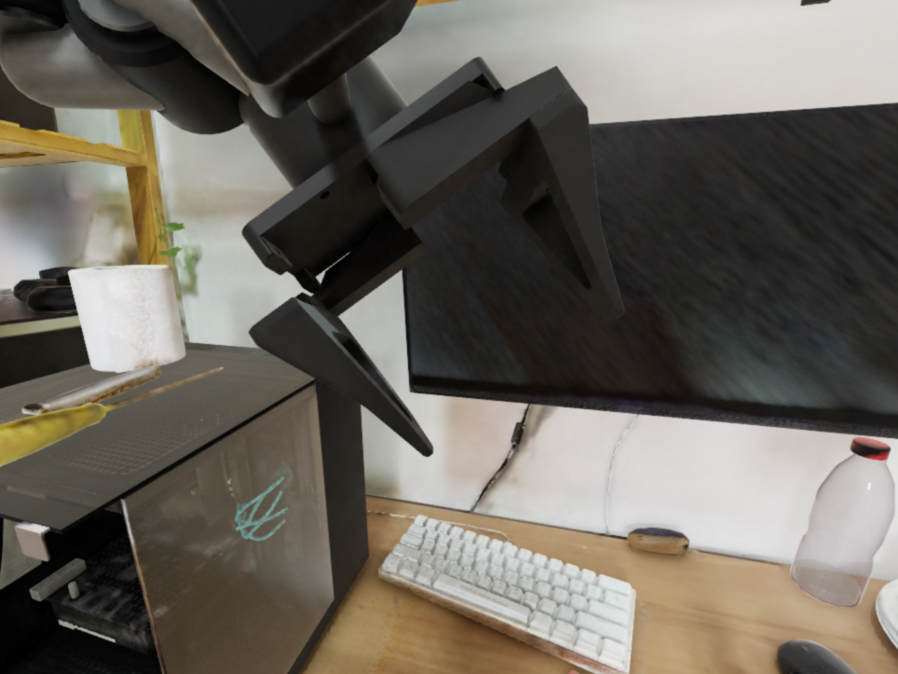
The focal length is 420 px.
The white keyboard @ (581, 613) — how long is it (centimetres)? Answer in JSON. Answer: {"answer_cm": 28.6}
Quick check: width of the white keyboard @ (581, 613) (centimetres)? Answer in JSON. Answer: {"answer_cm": 10.4}
What's the overall length of the translucent bottle @ (860, 522) (centimetres)? Answer in JSON. Answer: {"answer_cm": 18.1}
